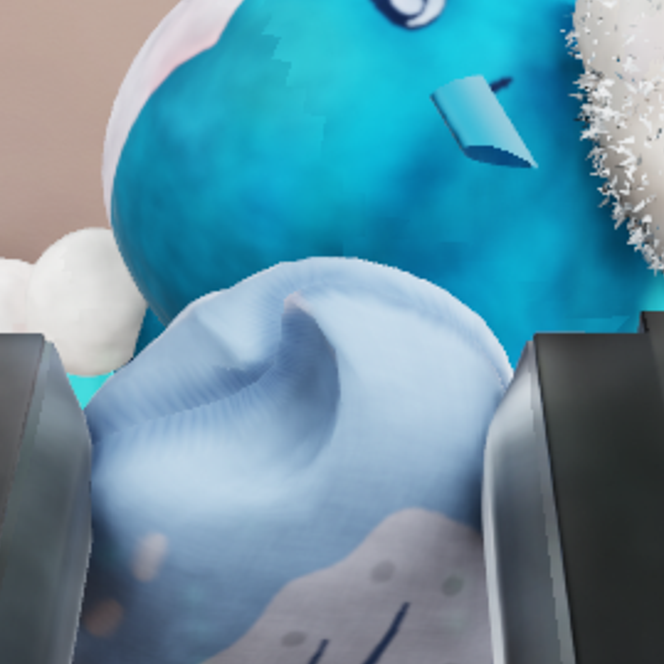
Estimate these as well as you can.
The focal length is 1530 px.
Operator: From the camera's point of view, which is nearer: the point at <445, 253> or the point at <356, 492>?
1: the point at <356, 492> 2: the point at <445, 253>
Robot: 1
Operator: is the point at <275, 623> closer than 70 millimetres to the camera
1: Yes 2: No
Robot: 2
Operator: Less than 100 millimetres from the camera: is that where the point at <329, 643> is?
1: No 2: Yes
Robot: 1
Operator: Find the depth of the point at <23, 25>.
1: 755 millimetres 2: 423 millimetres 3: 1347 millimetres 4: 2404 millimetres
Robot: 2
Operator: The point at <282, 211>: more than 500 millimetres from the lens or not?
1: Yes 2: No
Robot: 2
